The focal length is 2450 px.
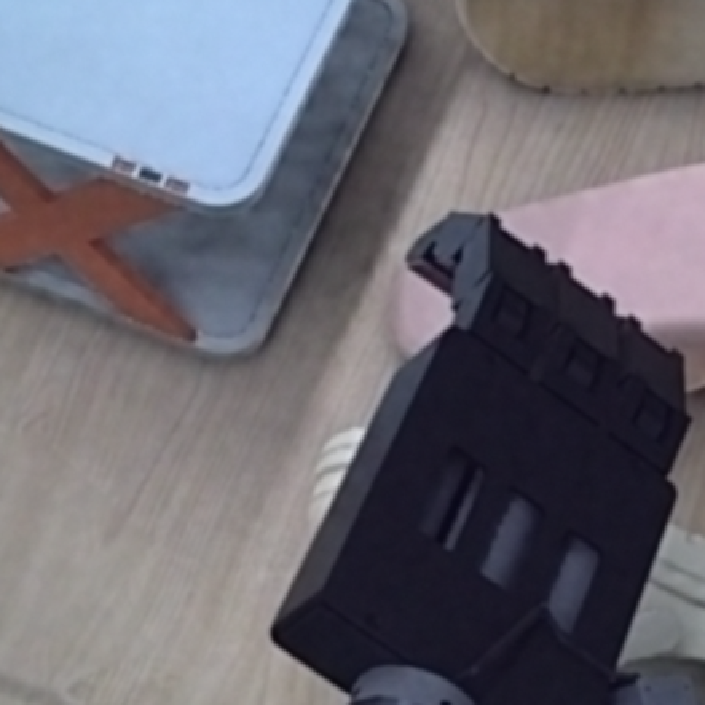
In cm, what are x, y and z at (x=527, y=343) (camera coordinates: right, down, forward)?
(6.3, -0.3, 87.9)

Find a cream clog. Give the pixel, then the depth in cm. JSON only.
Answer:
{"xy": [570, 19], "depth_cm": 128.0}

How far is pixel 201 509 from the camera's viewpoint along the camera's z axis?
48.58 inches

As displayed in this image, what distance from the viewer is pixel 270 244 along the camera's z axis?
4.212ft

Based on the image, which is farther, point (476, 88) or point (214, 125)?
point (476, 88)

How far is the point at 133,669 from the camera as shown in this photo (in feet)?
3.93

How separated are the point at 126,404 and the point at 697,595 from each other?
0.32m

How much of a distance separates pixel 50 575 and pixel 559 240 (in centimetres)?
30.5

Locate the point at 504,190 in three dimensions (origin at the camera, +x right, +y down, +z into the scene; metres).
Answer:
(0.082, -0.087, 1.316)

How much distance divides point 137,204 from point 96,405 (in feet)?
0.51

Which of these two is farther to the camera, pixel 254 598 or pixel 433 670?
pixel 254 598

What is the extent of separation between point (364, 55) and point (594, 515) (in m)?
0.53

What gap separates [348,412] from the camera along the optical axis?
4.130ft

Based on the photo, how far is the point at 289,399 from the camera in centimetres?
126.1

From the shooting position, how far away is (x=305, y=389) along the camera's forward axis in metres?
1.26

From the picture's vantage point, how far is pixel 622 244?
1224 millimetres

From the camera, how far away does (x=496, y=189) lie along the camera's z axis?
4.318 ft
